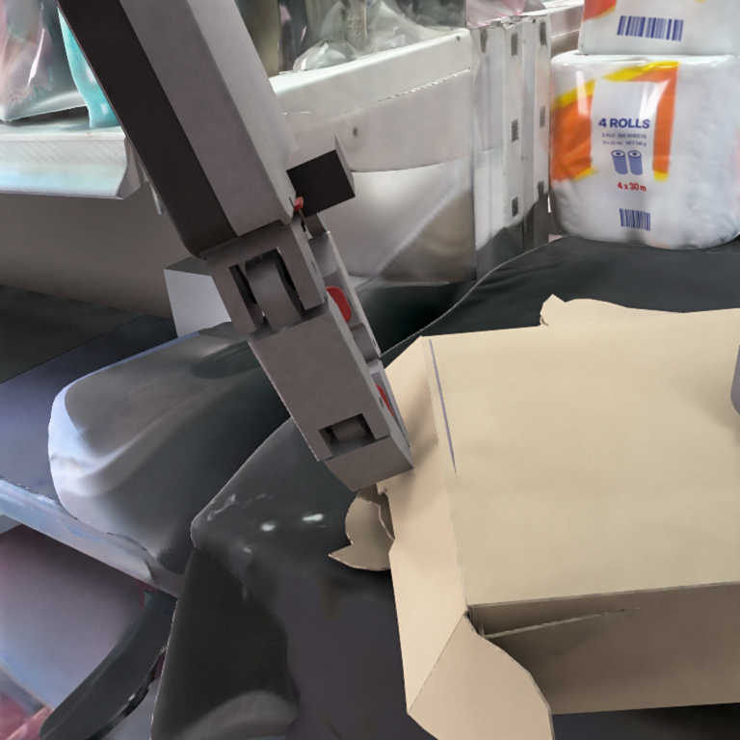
Estimate depth: point x=490, y=623. Answer in cm. Just the number.
31.0
From the camera's viewpoint, is point x=277, y=161 closer in than point x=203, y=473? Return a boolean.
True
Okay, point x=704, y=427 versus point x=556, y=608: which one's closer to the camera?
point x=556, y=608
Say the depth of point x=731, y=243. Answer in cm. Just the number.
85.2
